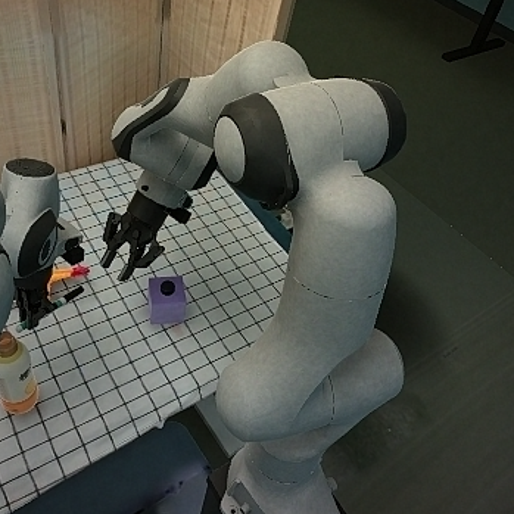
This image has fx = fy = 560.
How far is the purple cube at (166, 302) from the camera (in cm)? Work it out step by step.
Actual size: about 9.8 cm
Edges: (165, 277), (168, 323)
Size in the image = sqrt((168 - 165)^2 + (323 - 277)^2) = 46 px
Depth = focal length * actual size / size in the image = 560 * 9.8 / 46 = 119.3 cm
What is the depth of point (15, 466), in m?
0.950
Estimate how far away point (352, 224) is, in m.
0.537
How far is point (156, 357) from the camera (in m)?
1.131
